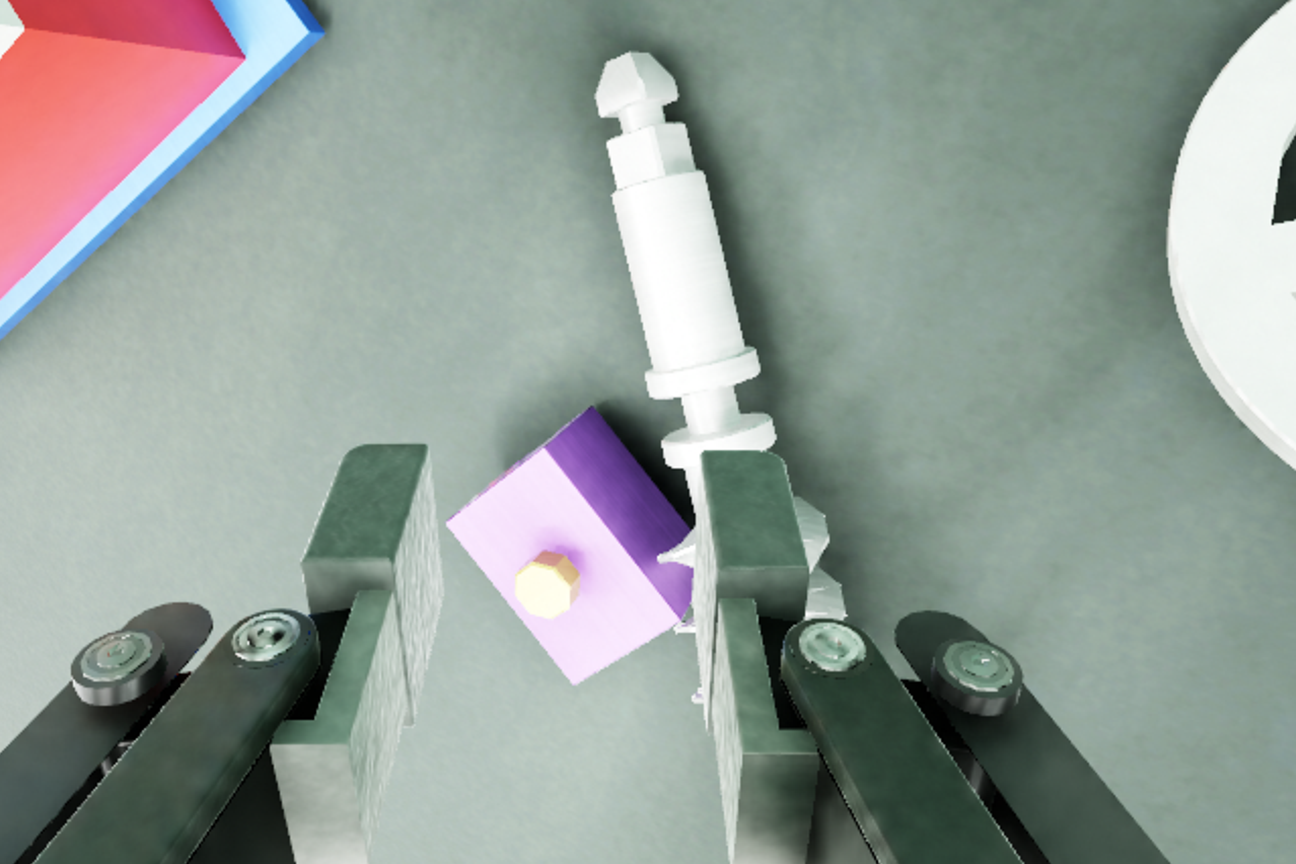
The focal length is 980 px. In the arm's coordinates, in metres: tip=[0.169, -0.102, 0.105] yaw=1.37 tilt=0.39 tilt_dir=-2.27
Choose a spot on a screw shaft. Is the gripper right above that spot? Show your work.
Screw shaft: at (684, 311)
Going straight down, the gripper lands at: (695, 387)
Offset right in the image ≈ -0.002 m
Offset up in the image ≈ 0.010 m
Image right, in the arm's axes = (cos(yaw), sin(yaw)) = (cos(1.37), sin(1.37)) = (0.199, 0.980)
Image up, in the arm's axes = (-sin(yaw), cos(yaw)) = (-0.980, 0.199)
Move = offset right · image right + offset up · image up = -0.002 · (0.199, 0.980) + 0.010 · (-0.980, 0.199) = (-0.010, 0.000) m
Goal = tip + move = (0.169, -0.102) + (-0.010, 0.000) = (0.159, -0.102) m
Length of the move = √((-0.010)² + 0.000²) = 0.010 m
Lined up (within 0.02 m)? 0.010 < 0.02, so yes
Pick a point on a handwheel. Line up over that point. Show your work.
Handwheel: at (1217, 299)
Going straight down, the gripper lands at: (695, 387)
Offset right in the image ≈ 0.061 m
Offset up in the image ≈ 0.020 m
Image right, in the arm's axes = (cos(yaw), sin(yaw)) = (cos(1.37), sin(1.37)) = (0.199, 0.980)
Image up, in the arm's axes = (-sin(yaw), cos(yaw)) = (-0.980, 0.199)
Move = offset right · image right + offset up · image up = 0.061 · (0.199, 0.980) + 0.020 · (-0.980, 0.199) = (-0.007, 0.064) m
Goal = tip + move = (0.169, -0.102) + (-0.007, 0.064) = (0.162, -0.038) m
Length of the move = √((-0.007)² + 0.064²) = 0.064 m
Lined up before the move (within 0.02 m)? 0.064 ≥ 0.02, so no
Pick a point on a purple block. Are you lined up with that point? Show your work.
Purple block: at (568, 572)
Going straight down, the gripper lands at: (695, 387)
Offset right in the image ≈ -0.017 m
Offset up in the image ≈ -0.029 m
Image right, in the arm's axes = (cos(yaw), sin(yaw)) = (cos(1.37), sin(1.37)) = (0.199, 0.980)
Image up, in the arm's axes = (-sin(yaw), cos(yaw)) = (-0.980, 0.199)
Move = offset right · image right + offset up · image up = -0.017 · (0.199, 0.980) + (-0.029) · (-0.980, 0.199) = (0.025, -0.022) m
Goal = tip + move = (0.169, -0.102) + (0.025, -0.022) = (0.194, -0.124) m
Length of the move = √(0.025² + (-0.022)²) = 0.033 m
Lined up (within 0.02 m)? 0.033 ≥ 0.02, so no
